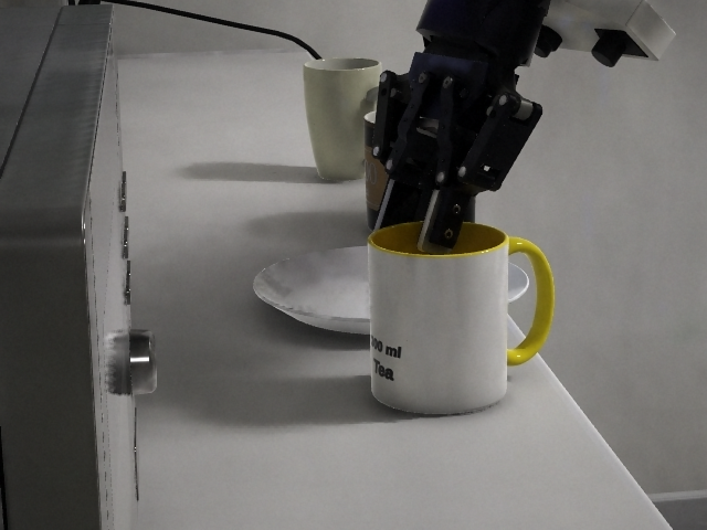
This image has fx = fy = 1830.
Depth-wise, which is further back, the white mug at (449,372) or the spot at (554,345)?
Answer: I think the spot at (554,345).
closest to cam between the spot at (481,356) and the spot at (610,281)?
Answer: The spot at (481,356) is in front.
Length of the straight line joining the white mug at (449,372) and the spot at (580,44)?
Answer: That's roughly 9.7 inches.
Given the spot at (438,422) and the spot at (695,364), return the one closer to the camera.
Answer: Should be the spot at (438,422).
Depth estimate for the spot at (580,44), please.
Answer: The camera is 45.3 inches from the spot at (580,44).
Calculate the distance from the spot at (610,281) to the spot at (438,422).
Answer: They're about 60.0 inches apart.
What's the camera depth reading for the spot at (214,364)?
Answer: 45.0 inches.
